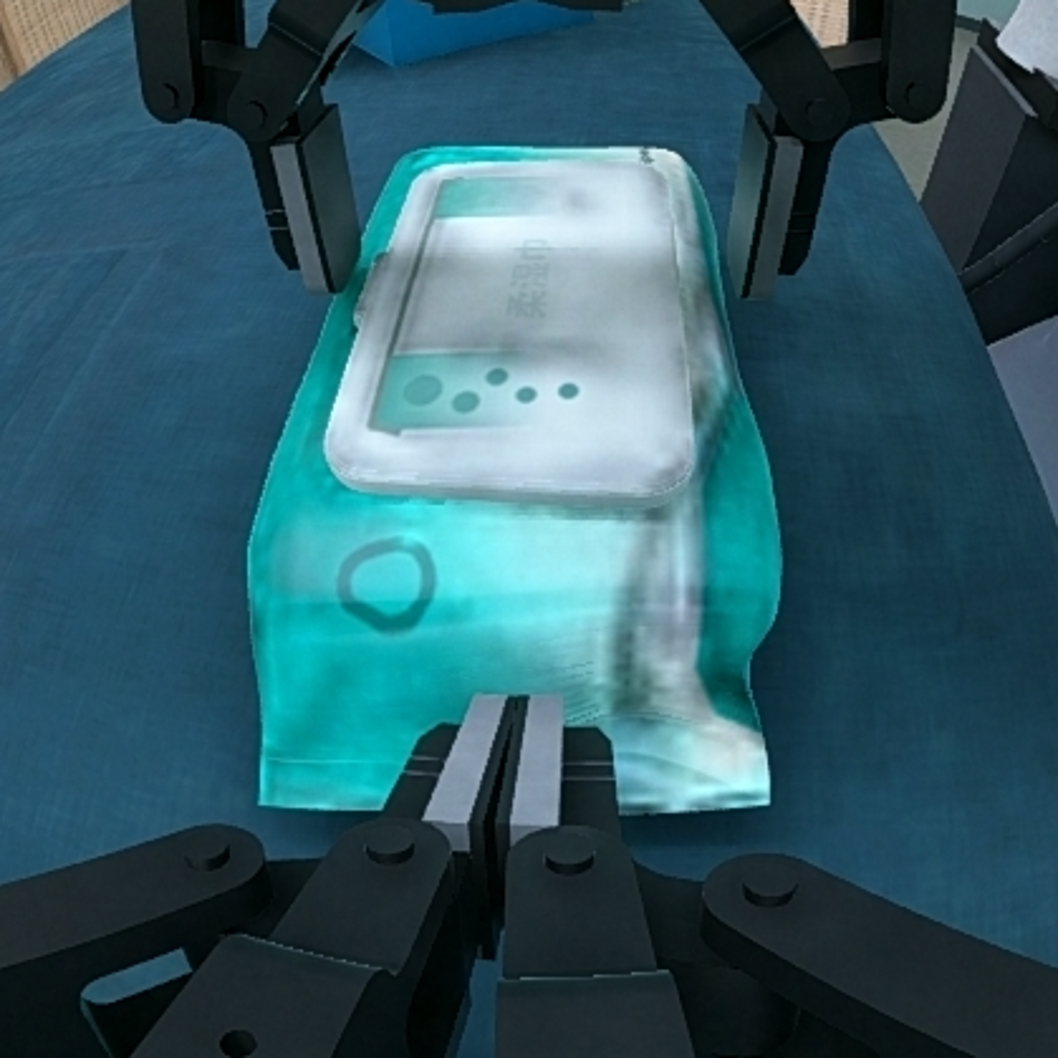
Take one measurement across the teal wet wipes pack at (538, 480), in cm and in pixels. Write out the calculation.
Actual size: about 9.2 cm
Endpoints: (268, 476), (772, 484)
Size in pixels = sqrt((772 - 268)^2 + (484 - 476)^2) = 504 px
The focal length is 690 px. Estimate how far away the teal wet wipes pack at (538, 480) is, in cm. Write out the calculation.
Depth = focal length * actual size / size in pixels = 690 * 9.2 / 504 = 12.6 cm
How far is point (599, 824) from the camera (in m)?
0.071
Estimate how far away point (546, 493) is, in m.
0.111
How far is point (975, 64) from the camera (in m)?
0.425
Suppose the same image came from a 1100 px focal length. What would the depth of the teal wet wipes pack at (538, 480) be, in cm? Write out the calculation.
Depth = focal length * actual size / size in pixels = 1100 * 9.2 / 504 = 20.1 cm
